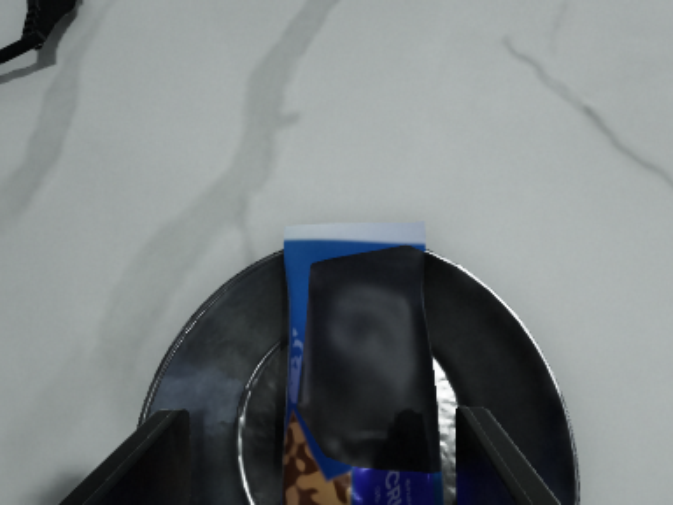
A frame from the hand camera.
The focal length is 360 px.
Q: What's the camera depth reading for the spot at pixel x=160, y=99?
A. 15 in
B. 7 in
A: B
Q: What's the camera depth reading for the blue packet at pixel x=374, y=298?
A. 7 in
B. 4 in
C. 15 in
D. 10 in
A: B
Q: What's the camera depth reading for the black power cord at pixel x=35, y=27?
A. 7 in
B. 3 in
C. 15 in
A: A
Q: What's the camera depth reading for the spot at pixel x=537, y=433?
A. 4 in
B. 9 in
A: A
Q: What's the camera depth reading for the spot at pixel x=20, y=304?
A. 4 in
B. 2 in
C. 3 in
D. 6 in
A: D
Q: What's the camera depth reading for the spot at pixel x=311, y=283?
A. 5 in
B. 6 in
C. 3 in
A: A
